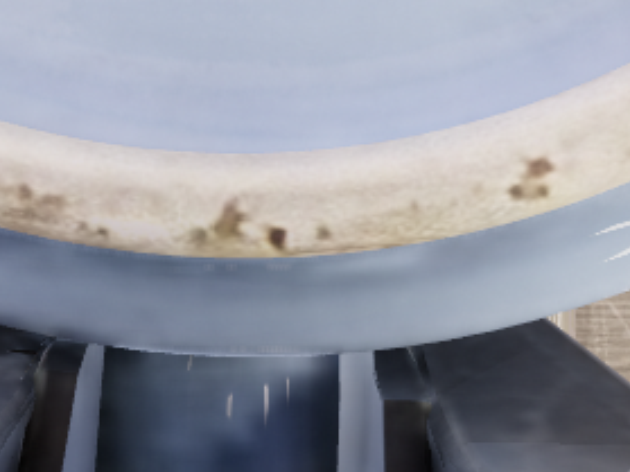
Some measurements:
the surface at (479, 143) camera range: 3.2 inches
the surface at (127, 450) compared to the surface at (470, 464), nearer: the surface at (470, 464)
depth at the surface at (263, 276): 3.3 inches
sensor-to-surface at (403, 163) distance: 3.2 inches
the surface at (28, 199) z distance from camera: 3.2 inches
